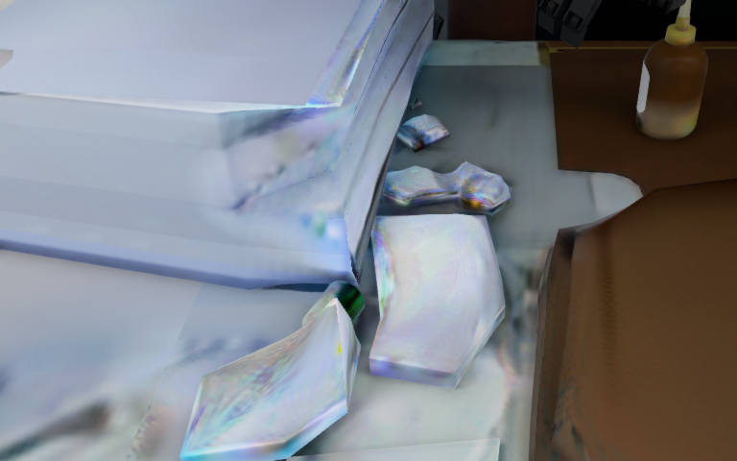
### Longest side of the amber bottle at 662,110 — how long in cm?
11.0

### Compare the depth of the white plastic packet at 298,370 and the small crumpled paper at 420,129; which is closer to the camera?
white plastic packet

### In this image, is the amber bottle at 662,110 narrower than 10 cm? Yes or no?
yes

